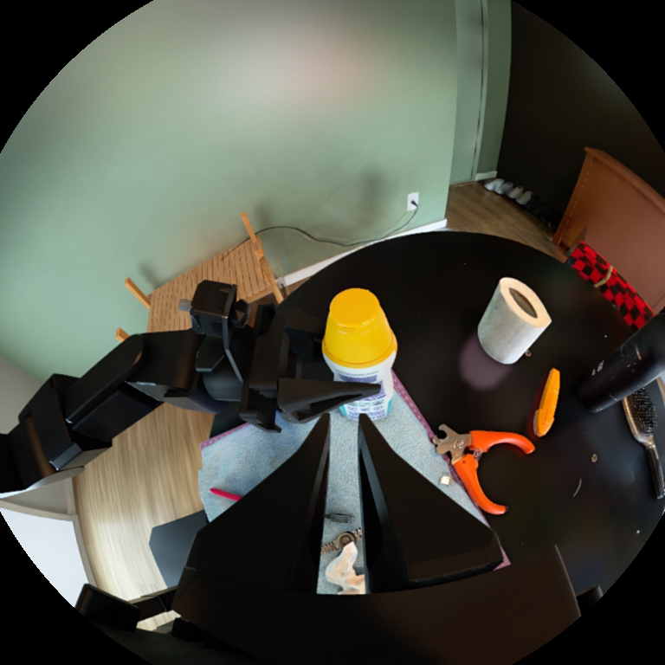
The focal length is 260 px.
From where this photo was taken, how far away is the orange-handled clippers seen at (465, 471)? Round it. 25 cm
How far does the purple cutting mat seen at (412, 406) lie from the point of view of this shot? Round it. 32 cm
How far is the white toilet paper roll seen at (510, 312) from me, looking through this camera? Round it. 26 cm
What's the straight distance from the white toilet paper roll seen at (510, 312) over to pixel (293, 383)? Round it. 26 cm
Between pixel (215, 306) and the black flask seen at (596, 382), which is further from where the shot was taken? the black flask seen at (596, 382)
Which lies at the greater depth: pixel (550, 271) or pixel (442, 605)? pixel (550, 271)
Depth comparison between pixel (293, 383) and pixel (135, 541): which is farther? pixel (135, 541)
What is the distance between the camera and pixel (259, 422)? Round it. 18 cm
